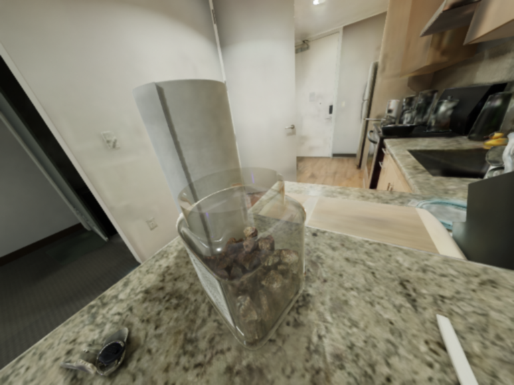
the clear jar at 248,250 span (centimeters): 19.4
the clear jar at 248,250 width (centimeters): 12.8
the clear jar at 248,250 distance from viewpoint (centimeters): 11.9
